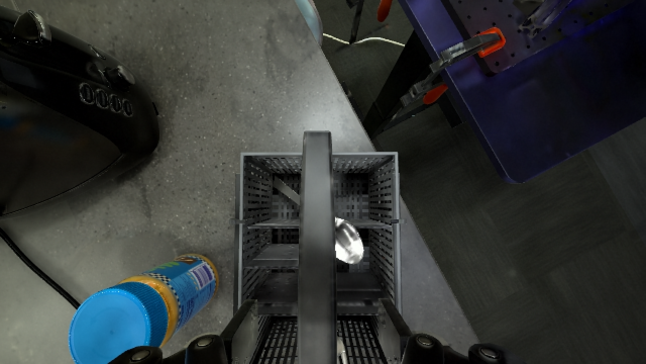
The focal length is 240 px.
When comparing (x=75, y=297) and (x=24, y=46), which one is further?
(x=75, y=297)

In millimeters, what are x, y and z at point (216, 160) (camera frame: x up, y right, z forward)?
(31, -151, 342)

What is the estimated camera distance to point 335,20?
135.7 centimetres

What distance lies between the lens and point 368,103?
1.328 metres

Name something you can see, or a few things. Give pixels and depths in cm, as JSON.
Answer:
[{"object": "grey cutlery basket", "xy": [320, 299], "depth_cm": 12.1}, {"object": "peanut butter jar", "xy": [178, 284], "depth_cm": 24.9}, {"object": "black cable", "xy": [25, 259], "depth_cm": 32.5}]

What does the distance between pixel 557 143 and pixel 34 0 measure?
2.581ft

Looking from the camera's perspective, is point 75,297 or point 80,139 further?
point 75,297

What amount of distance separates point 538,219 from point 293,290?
1.570 meters

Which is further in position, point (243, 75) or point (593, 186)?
point (593, 186)

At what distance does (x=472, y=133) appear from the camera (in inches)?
51.93

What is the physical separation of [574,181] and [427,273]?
5.134ft

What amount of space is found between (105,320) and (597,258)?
1.984 metres

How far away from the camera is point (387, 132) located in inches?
51.91

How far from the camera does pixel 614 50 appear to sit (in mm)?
347

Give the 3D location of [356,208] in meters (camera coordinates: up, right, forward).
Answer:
(-0.037, 0.047, 0.335)

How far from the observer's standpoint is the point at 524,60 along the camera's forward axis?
0.344 m

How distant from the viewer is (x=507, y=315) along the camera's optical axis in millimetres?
1261

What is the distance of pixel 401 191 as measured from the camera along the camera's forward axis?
1299 millimetres
